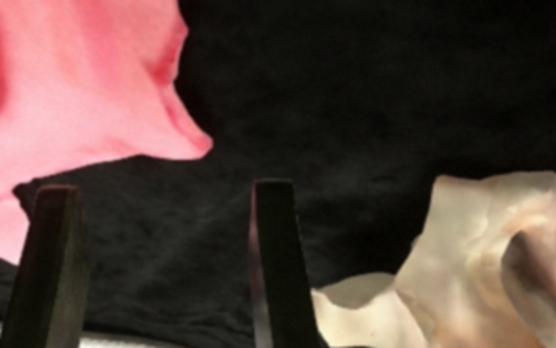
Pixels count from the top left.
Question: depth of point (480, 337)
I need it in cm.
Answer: 17.7

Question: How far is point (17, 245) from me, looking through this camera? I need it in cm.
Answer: 26.6

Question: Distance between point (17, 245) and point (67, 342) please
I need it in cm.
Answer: 17.6

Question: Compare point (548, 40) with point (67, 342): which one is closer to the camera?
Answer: point (67, 342)

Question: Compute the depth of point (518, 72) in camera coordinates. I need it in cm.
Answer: 16.0

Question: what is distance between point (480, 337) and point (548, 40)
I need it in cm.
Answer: 7.4

